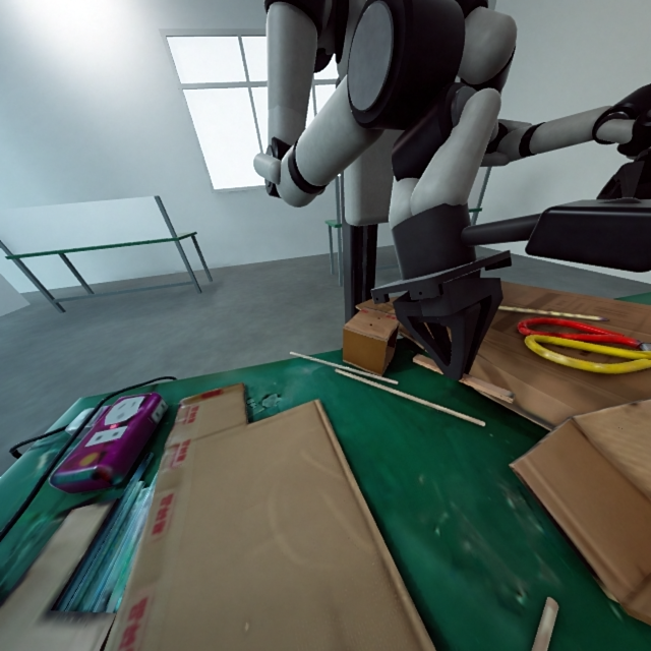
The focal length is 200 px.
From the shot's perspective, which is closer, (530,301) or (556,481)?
(556,481)

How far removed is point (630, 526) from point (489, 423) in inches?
3.96

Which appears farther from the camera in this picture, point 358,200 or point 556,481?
point 358,200

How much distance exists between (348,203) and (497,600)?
66.3cm

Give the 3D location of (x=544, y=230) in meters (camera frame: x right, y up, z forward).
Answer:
(0.107, 0.046, 0.097)

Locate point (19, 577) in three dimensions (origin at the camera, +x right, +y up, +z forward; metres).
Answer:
(-0.253, -0.209, 0.165)

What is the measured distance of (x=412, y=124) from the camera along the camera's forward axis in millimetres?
159

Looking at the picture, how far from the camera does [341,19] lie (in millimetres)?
351

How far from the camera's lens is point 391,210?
174 millimetres

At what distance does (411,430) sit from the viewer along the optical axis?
240mm

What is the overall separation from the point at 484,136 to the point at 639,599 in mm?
314

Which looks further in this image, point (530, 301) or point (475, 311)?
point (530, 301)

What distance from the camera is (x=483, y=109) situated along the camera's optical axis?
129 millimetres

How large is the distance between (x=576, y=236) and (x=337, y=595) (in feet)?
0.826

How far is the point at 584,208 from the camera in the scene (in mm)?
86

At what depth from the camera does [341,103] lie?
0.571 ft

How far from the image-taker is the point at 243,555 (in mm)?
155
